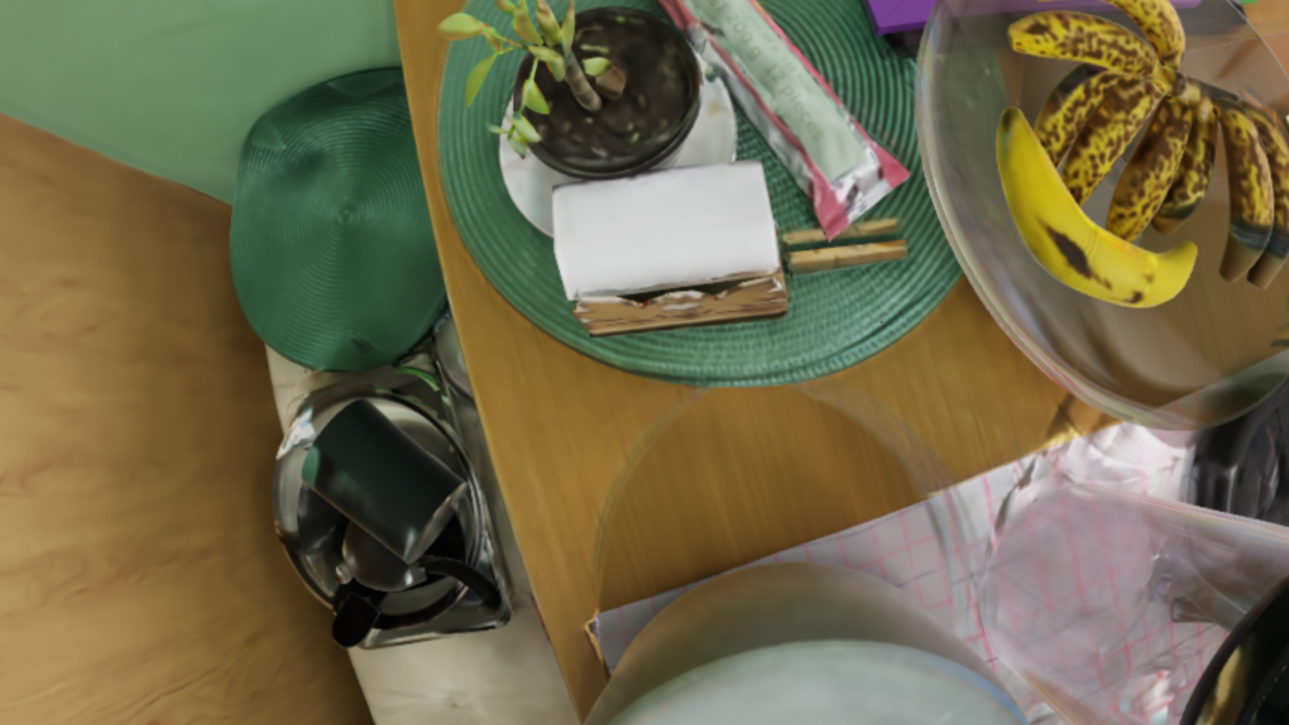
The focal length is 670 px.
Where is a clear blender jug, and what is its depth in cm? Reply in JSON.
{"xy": [1105, 623], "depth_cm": 23.0}
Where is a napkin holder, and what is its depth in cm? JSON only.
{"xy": [608, 255], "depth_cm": 33.7}
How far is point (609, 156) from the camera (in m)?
0.341
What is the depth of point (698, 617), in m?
0.292
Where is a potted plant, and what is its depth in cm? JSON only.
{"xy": [639, 105], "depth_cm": 34.1}
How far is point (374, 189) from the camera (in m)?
0.718
